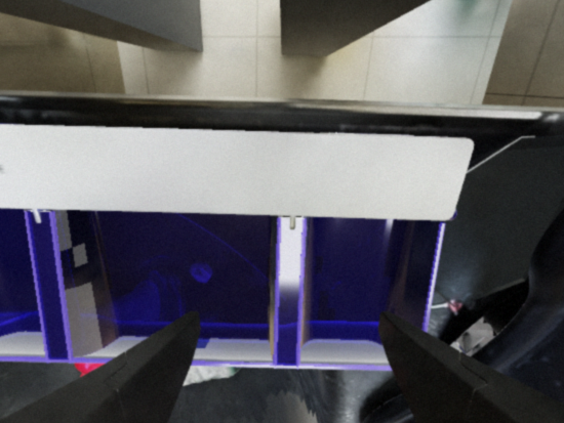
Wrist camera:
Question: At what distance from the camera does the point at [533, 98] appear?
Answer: Approximately 0.757 m.

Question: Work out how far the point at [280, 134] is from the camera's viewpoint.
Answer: Approximately 0.113 m.

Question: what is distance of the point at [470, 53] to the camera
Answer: Approximately 0.891 m.

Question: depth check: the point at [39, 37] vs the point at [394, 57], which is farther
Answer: The point at [394, 57].

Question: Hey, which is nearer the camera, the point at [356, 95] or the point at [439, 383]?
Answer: The point at [439, 383].

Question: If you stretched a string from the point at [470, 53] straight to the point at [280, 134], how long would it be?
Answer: Approximately 1.073 m.

